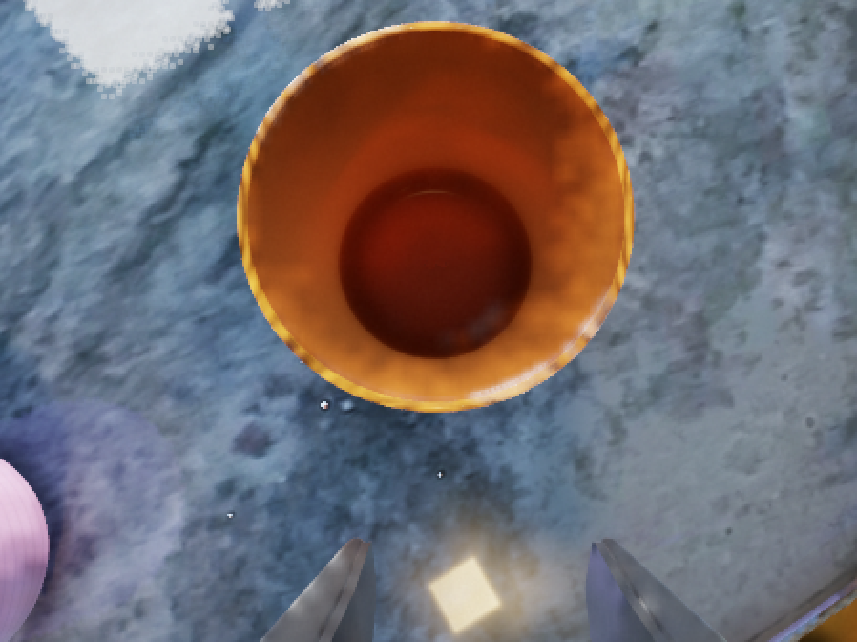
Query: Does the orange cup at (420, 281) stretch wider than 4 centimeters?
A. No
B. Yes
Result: B. Yes
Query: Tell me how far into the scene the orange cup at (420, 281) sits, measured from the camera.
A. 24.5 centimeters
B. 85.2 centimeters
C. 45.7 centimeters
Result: A. 24.5 centimeters
